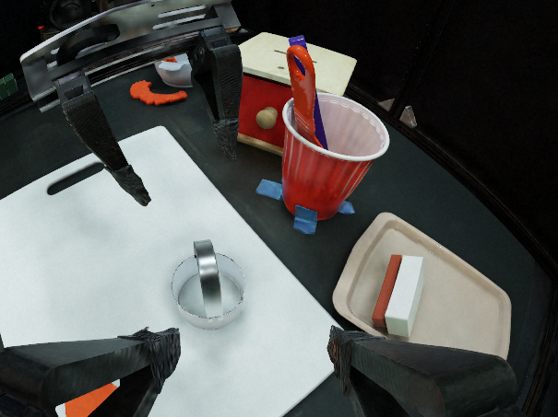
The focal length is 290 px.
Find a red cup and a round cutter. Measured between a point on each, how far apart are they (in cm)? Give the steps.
Red cup: pixel (350, 131), depth ~ 29.0 cm
Round cutter: pixel (206, 271), depth ~ 17.2 cm
Gap across the image ~ 17.4 cm
Depth gap = 29.0 - 17.2 = 11.8 cm
Straight-line distance = sqrt(gap across the image**2 + depth gap**2) = sqrt(17.4**2 + 11.8**2) = 21.0 cm
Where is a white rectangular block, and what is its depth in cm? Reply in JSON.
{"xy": [398, 309], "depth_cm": 22.0}
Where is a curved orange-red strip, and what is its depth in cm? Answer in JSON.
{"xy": [137, 92], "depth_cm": 40.9}
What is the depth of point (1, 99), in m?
0.377
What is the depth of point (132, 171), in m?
0.159
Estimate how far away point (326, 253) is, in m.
0.291
